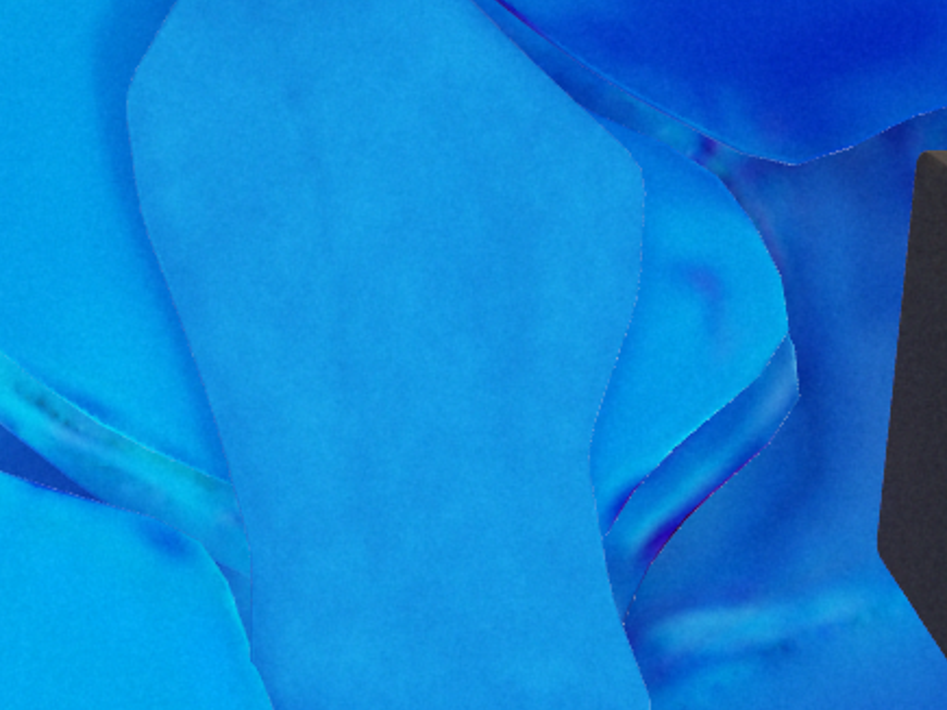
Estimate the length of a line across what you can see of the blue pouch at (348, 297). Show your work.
Physical size: about 5.4 cm
Edge pixels: (174, 305), (637, 286)
Apparent size = sqrt((637 - 174)^2 + (305 - 286)^2) = 463 px
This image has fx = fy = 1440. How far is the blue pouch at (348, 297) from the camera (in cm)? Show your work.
Distance from the camera = focal length * physical size / apparent size = 1440 * 5.4 / 463 = 16.8 cm
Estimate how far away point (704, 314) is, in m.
0.17
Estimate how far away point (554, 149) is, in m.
0.17
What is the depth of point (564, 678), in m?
0.17
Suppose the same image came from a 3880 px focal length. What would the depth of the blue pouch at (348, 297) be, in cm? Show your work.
Distance from the camera = focal length * physical size / apparent size = 3880 * 5.4 / 463 = 45.3 cm
